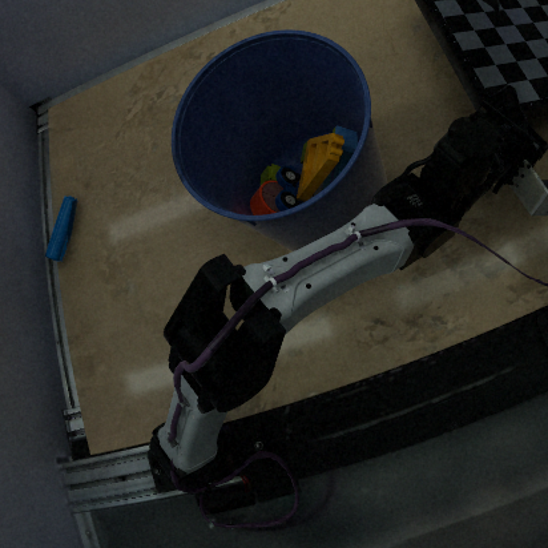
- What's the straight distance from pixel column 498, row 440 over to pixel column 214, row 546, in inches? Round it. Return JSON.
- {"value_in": 17}
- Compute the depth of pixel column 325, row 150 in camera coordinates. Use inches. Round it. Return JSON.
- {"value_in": 31}
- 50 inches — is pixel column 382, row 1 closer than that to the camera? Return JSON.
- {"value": true}
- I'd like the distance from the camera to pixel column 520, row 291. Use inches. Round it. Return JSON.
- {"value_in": 30}
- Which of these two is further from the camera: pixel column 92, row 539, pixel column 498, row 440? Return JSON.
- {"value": "pixel column 92, row 539"}
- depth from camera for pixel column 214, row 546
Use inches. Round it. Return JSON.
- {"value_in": 33}
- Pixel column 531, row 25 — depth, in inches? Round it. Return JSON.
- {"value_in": 29}
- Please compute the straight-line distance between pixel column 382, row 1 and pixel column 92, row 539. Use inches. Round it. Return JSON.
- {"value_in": 42}
